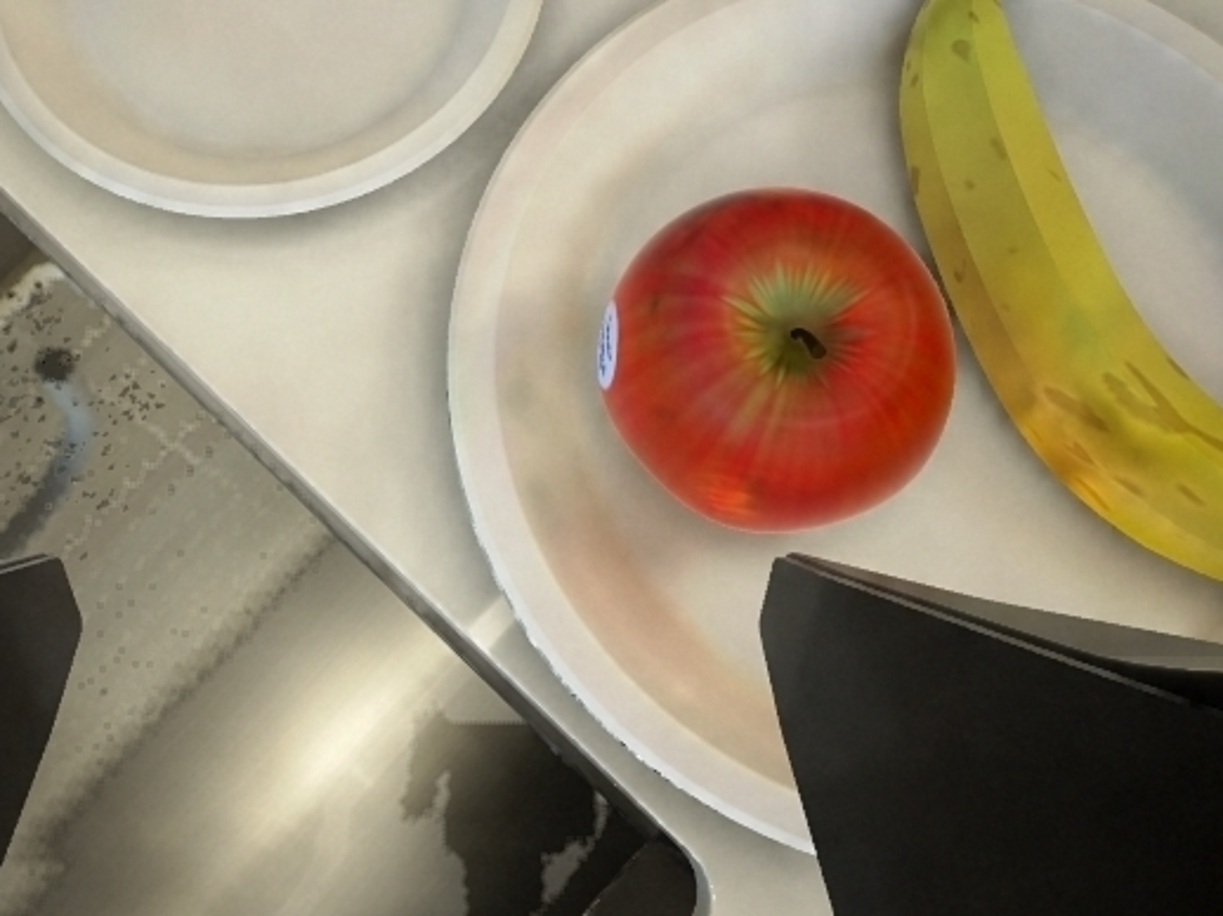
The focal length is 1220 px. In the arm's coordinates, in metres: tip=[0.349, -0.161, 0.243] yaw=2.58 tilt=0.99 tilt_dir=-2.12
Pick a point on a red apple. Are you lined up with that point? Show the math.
Red apple: at (796, 324)
Going straight down, the gripper lands at: (472, 704)
Gap right in the image: about 0.068 m
Gap up in the image: about 0.064 m
Image right, in the arm's axes = (cos(yaw), sin(yaw)) = (cos(2.58), sin(2.58)) = (-0.846, 0.533)
Image up, in the arm's axes = (-sin(yaw), cos(yaw)) = (-0.533, -0.846)
Move = gap right * image right + gap up * image up = 0.068 * (-0.846, 0.533) + 0.064 * (-0.533, -0.846) = (-0.092, -0.018) m
Target = tip + move = (0.349, -0.161) + (-0.092, -0.018) = (0.257, -0.179) m
Distance to move = sqrt((-0.092)^2 + (-0.018)^2) = 0.094 m
Lined up (within 0.02 m)? 0.094 >= 0.02, so no
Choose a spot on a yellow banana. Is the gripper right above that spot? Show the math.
Yellow banana: at (1193, 473)
Going straight down, the gripper lands at: (472, 704)
Gap right in the image: about 0.158 m
Gap up in the image: about 0.040 m
Image right, in the arm's axes = (cos(yaw), sin(yaw)) = (cos(2.58), sin(2.58)) = (-0.846, 0.533)
Image up, in the arm's axes = (-sin(yaw), cos(yaw)) = (-0.533, -0.846)
Move = gap right * image right + gap up * image up = 0.158 * (-0.846, 0.533) + 0.040 * (-0.533, -0.846) = (-0.155, 0.050) m
Target = tip + move = (0.349, -0.161) + (-0.155, 0.050) = (0.194, -0.111) m
Distance to move = sqrt((-0.155)^2 + 0.050^2) = 0.163 m
Lined up (within 0.02 m)? 0.163 >= 0.02, so no
